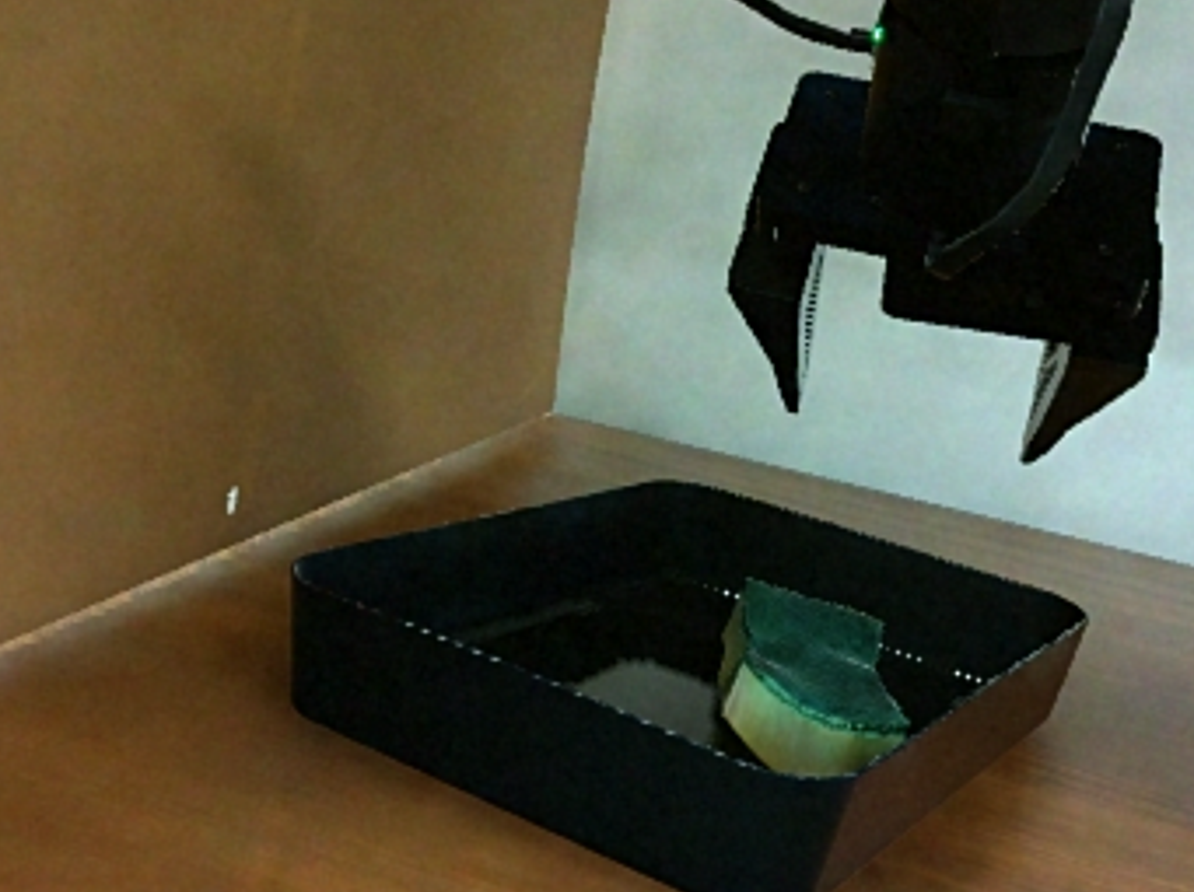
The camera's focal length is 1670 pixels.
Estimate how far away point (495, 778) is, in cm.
45.7
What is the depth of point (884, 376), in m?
0.978
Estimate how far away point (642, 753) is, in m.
0.427
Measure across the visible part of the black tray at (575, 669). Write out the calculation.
Real span ≈ 21.7 cm
Edge pixels: (291, 565), (972, 779)
Apparent span = √((972 − 291)² + (779 − 565)²) = 714 px
